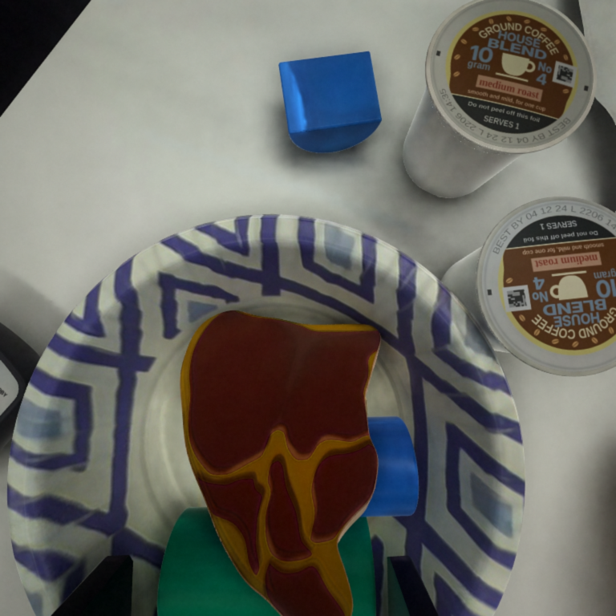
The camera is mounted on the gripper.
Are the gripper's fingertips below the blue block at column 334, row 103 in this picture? Yes.
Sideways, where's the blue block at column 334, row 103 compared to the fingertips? Right by 23 mm.
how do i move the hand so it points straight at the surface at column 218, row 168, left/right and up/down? Left by 25 mm, up by 140 mm.
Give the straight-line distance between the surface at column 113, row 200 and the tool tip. 147 mm.
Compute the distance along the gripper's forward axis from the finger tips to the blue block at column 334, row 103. 15 mm.
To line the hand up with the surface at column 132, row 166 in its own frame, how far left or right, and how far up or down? Left by 62 mm, up by 141 mm.
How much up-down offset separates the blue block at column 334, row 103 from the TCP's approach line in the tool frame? Up by 156 mm.
